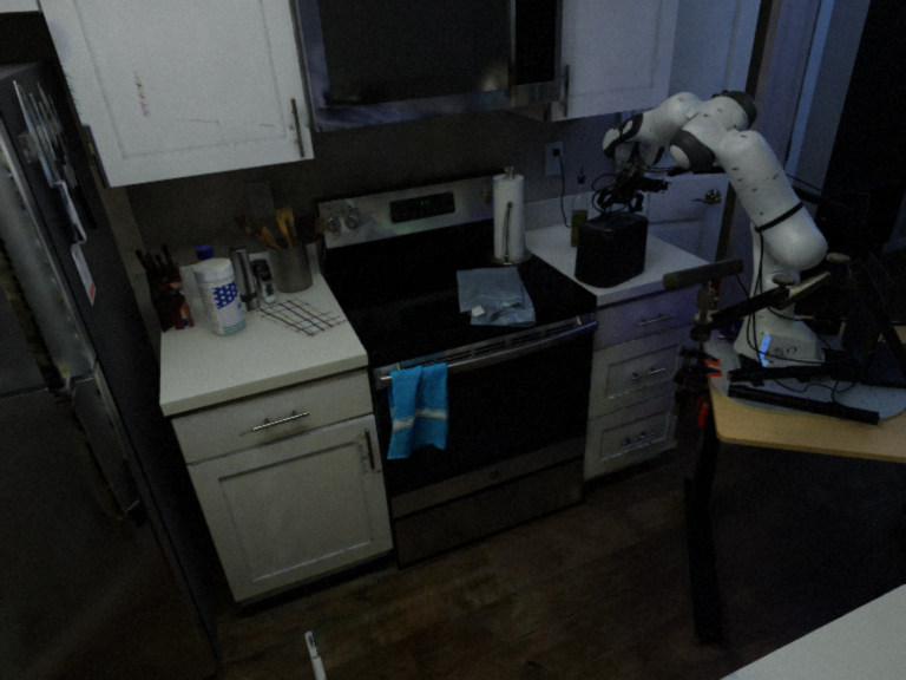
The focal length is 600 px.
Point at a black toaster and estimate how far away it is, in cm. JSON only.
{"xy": [611, 265], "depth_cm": 192.0}
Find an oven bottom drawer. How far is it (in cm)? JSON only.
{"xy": [520, 501], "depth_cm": 222.3}
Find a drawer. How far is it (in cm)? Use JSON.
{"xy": [229, 437], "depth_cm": 165.4}
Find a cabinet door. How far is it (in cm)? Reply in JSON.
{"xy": [313, 476], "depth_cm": 182.2}
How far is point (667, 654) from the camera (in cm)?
183.5
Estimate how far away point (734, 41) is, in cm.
233.0
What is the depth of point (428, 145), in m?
2.173
